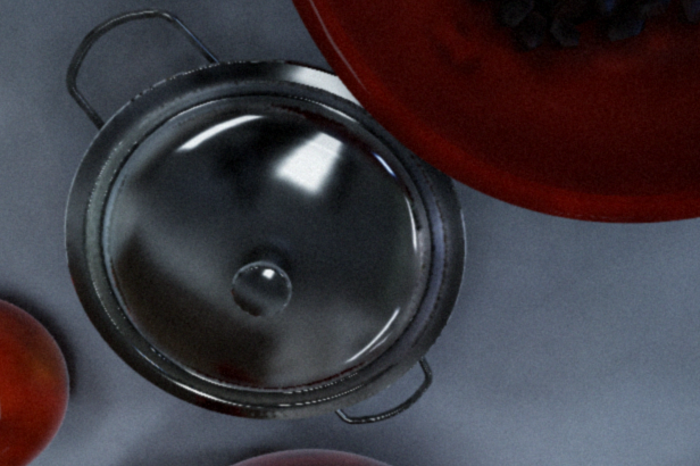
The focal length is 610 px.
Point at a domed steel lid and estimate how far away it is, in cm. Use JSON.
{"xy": [218, 273], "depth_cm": 14.8}
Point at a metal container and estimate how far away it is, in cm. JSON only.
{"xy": [188, 34], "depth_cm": 13.9}
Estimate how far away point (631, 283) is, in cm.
20.4
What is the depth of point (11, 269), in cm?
20.1
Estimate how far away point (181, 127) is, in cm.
13.7
